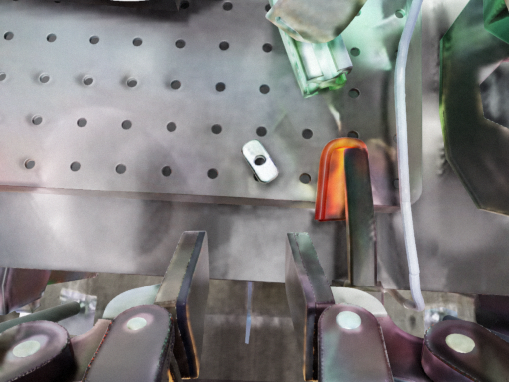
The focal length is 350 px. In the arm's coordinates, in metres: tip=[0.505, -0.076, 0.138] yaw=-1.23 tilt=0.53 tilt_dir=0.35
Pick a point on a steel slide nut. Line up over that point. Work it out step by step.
Steel slide nut: pixel (264, 169)
Going straight down, the gripper lands at: (252, 251)
Gap right in the image ≈ 0.007 m
Gap up in the image ≈ 0.043 m
Image right, in the arm's axes = (cos(yaw), sin(yaw)) = (cos(-1.23), sin(-1.23)) = (0.334, -0.942)
Image up, in the arm's axes = (-sin(yaw), cos(yaw)) = (0.942, 0.334)
Move = gap right × image right + gap up × image up = 0.007 × (0.334, -0.942) + 0.043 × (0.942, 0.334) = (0.043, 0.008) m
Goal = tip + move = (0.505, -0.076) + (0.043, 0.008) = (0.548, -0.068) m
Distance to move = √(0.043² + 0.008²) = 0.044 m
Lined up before the move (within 0.02 m)? 0.044 ≥ 0.02, so no
